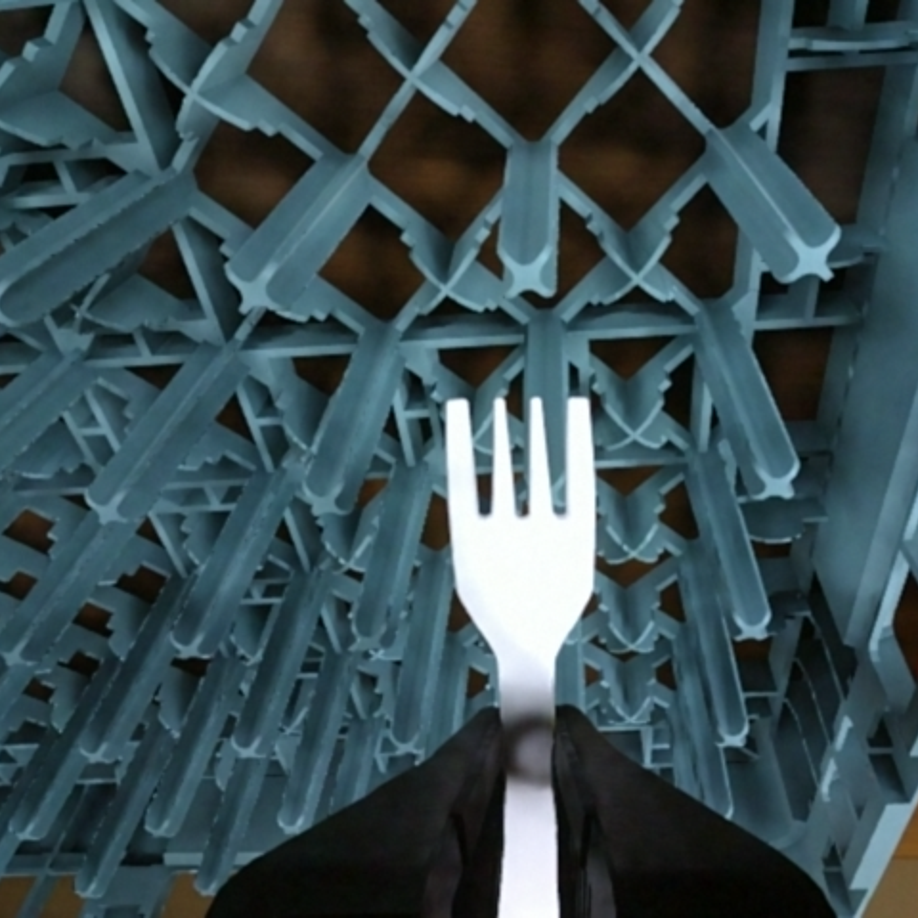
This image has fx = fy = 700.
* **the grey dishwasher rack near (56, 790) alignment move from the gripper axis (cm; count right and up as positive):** -19.1, -10.9
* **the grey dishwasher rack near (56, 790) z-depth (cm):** 28.0
